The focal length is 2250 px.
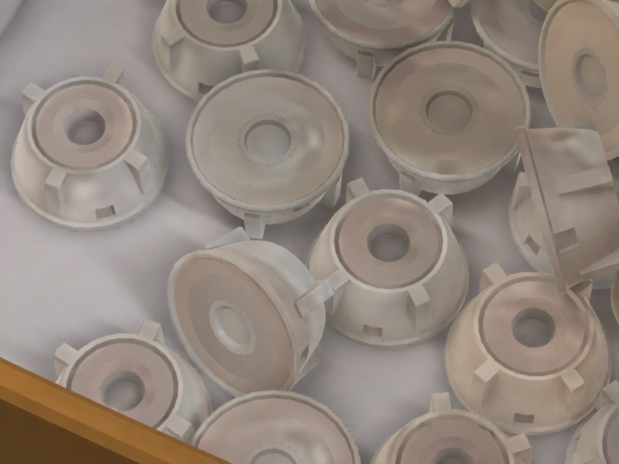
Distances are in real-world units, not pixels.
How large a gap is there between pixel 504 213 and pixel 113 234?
93 mm

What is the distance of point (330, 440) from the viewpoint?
0.492 m

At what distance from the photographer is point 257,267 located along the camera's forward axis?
1.616 ft

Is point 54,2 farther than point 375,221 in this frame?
Yes

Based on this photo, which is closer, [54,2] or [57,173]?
[57,173]

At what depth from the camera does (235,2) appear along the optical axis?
551mm

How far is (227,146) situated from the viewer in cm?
52.7

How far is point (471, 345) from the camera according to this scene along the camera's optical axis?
50.4 centimetres

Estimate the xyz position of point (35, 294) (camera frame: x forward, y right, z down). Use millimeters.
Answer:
(528, -64, 15)

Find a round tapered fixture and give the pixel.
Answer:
(428,130)

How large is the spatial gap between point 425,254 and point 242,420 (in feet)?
0.191

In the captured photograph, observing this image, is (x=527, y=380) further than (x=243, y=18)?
No

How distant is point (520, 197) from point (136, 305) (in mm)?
93

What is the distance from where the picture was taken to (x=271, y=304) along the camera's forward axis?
490 millimetres

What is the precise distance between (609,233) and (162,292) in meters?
0.109

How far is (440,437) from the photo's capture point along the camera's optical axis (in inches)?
19.34

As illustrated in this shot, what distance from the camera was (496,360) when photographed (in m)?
0.501

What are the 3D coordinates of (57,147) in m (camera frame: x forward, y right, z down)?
(0.527, -0.059, -0.020)
